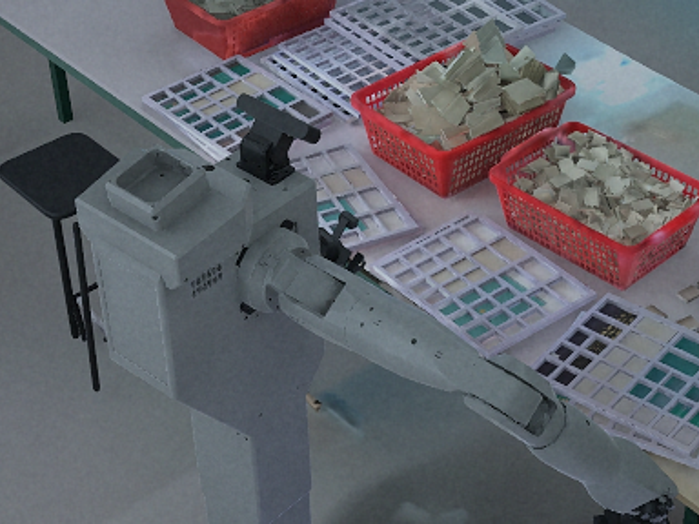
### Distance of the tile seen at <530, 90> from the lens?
About 4.16 m.

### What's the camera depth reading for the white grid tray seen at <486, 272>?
About 3.88 m.

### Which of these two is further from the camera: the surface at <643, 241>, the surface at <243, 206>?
The surface at <643, 241>.

